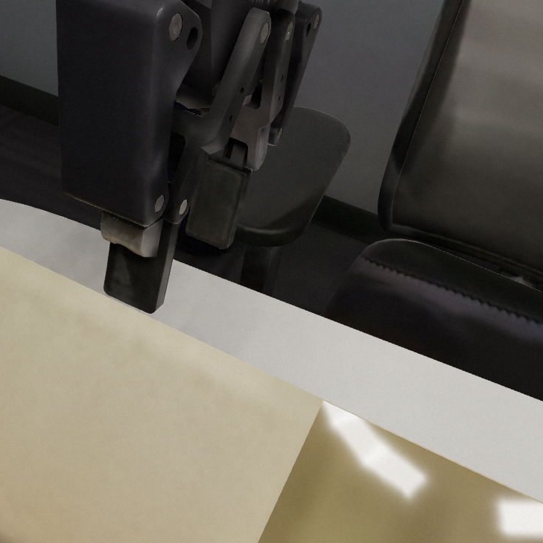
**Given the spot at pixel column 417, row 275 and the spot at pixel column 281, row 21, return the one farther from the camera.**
spot at pixel column 417, row 275

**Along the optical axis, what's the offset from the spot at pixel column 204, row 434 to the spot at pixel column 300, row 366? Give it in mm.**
238

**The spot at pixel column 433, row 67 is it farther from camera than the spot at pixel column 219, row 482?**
Yes.

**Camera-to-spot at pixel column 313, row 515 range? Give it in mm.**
80

